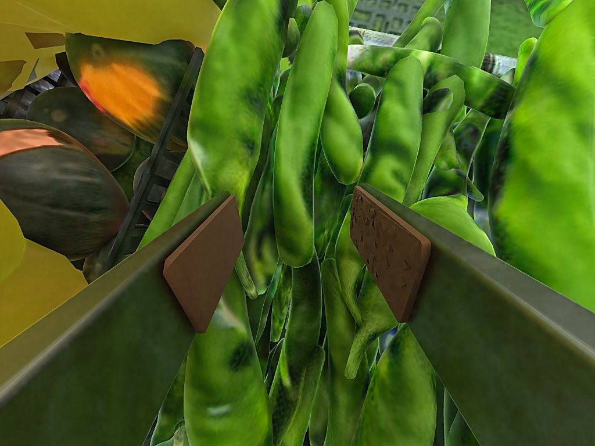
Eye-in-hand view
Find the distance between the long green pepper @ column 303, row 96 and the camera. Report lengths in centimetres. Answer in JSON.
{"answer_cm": 9.6}

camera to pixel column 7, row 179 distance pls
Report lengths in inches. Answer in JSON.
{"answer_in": 5.1}

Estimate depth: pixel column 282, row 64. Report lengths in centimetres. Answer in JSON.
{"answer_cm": 21.8}

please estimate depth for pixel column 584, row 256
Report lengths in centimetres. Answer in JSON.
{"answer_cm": 7.4}

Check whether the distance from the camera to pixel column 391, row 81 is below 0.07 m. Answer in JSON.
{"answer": false}

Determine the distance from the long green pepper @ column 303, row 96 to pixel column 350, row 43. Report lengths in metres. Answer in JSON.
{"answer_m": 0.126}

